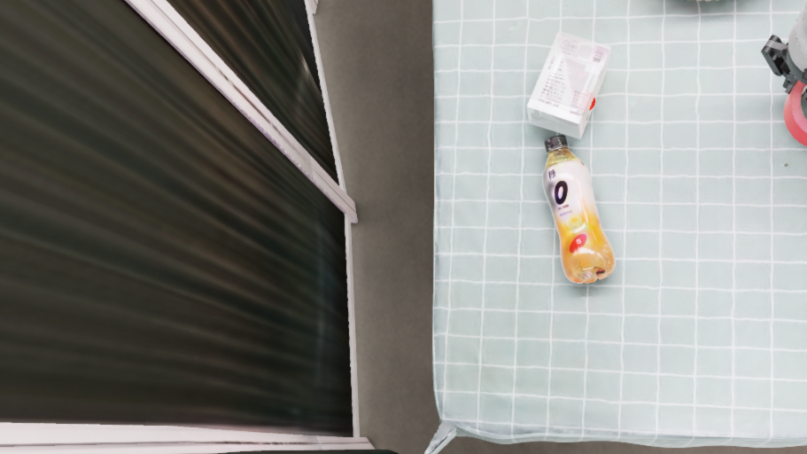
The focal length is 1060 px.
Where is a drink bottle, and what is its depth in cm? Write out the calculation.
Location: (559, 180)
Edges: (559, 147), (593, 281)
Size in pixels = √((593 - 559)² + (281 - 147)²) = 138 px
Real size ≈ 19.2 cm
Distance = focal length × real size / size in pixels = 1060 × 19.2 / 138 = 147.5 cm
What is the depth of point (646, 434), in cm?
141.3
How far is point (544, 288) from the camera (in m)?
1.47
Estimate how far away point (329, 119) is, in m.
2.25
